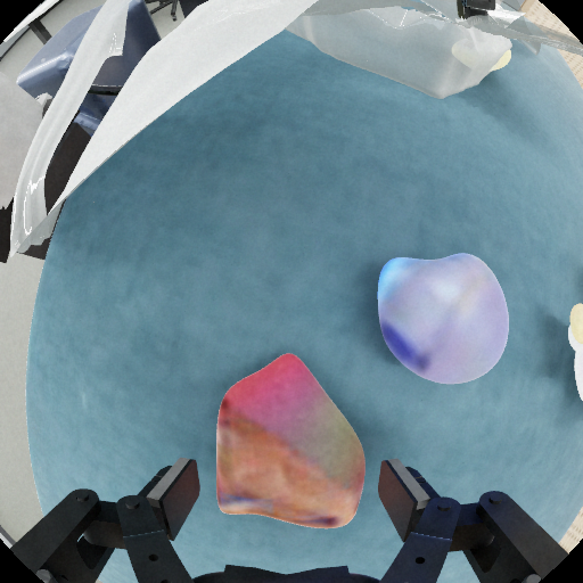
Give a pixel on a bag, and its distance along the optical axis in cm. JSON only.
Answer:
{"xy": [182, 55], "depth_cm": 6.1}

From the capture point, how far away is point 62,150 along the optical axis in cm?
16.1

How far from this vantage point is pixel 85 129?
0.951 ft

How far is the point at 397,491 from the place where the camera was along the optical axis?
7.6 centimetres

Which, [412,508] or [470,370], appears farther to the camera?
[470,370]

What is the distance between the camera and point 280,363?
0.123 metres

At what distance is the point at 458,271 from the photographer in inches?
3.72

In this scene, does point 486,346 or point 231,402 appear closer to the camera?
point 486,346

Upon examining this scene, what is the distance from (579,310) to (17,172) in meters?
0.448

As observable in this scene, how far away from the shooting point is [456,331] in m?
0.088

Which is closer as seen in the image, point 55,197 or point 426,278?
point 426,278

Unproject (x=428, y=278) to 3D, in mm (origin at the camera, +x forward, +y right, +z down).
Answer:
(97, 56, -5)

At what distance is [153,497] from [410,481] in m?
0.095

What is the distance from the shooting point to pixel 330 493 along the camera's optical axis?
96 mm

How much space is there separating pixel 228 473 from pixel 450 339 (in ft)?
0.373

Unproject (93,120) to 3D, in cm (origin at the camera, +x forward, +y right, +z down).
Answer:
(28.4, -33.0, -28.6)

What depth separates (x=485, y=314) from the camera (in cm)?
8.7

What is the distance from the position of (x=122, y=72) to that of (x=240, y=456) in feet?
1.709
